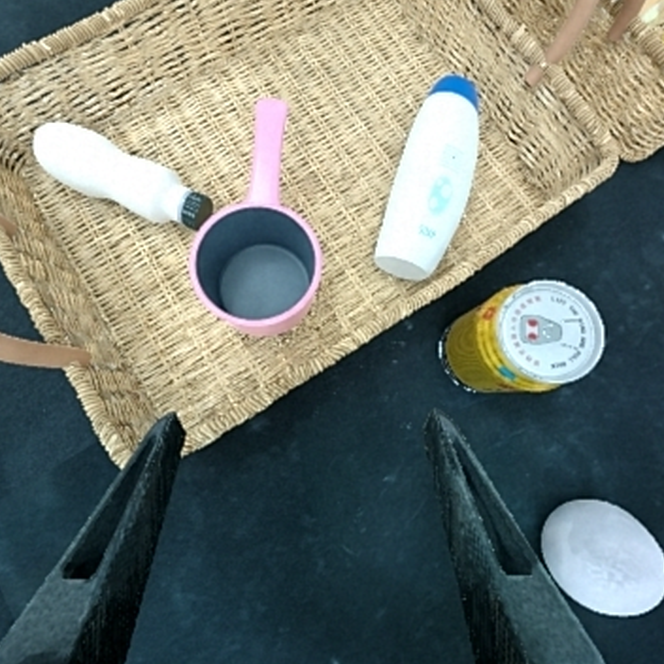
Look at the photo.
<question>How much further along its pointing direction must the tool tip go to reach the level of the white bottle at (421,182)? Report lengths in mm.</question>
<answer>185mm.</answer>
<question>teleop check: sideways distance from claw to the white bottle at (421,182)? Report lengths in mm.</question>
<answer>80mm right.</answer>
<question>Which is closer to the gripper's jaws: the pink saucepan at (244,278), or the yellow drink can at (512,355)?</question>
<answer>The yellow drink can.</answer>
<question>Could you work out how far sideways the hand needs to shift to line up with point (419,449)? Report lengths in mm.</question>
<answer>84mm right.</answer>
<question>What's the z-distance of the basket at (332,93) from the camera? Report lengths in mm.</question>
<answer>303mm.</answer>
